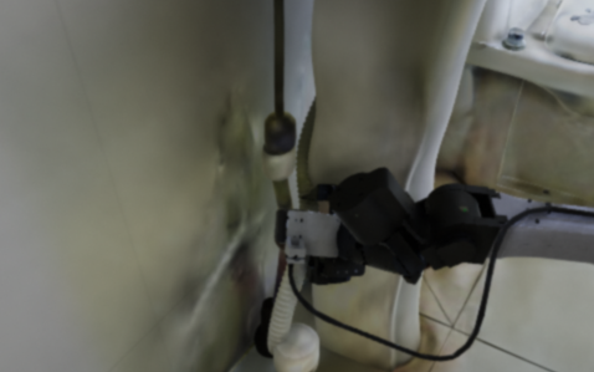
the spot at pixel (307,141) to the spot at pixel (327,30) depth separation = 16.4 cm
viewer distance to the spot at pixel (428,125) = 67.1 cm
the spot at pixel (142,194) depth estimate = 65.3 cm
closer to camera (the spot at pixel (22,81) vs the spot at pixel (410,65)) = the spot at pixel (22,81)
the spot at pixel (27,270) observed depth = 54.9 cm
